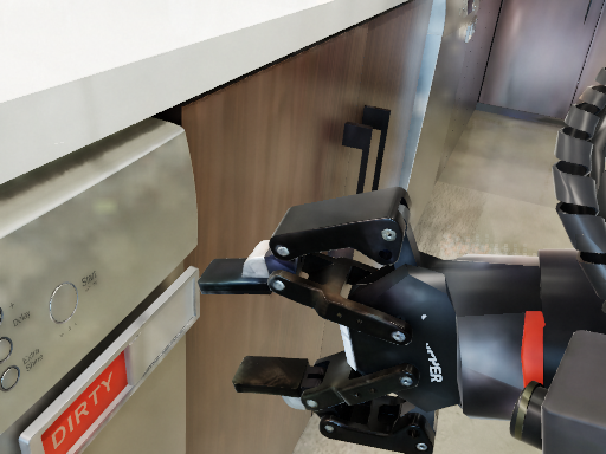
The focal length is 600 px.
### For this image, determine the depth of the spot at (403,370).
approx. 27.1 cm

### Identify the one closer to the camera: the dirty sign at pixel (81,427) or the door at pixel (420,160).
the dirty sign

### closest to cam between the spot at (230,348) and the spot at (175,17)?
the spot at (175,17)

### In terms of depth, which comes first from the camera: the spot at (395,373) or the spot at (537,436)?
the spot at (537,436)

